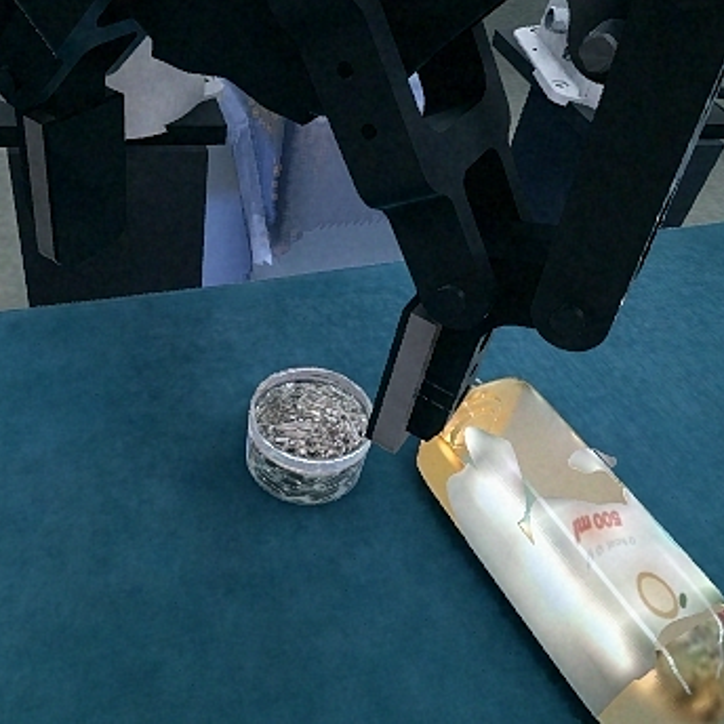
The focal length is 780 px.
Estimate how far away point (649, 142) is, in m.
0.10
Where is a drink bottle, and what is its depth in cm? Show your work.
Location: (596, 567)
Opposite edges: (524, 622), (658, 522)
Apparent size = √((658 − 524)² + (622 − 522)²) = 167 px
Physical size ≈ 6.9 cm
Depth = focal length × physical size / apparent size = 780 × 6.9 / 167 = 32.2 cm
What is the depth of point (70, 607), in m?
0.32
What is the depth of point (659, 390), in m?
0.47
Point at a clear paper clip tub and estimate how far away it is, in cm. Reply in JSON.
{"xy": [318, 485], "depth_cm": 35.7}
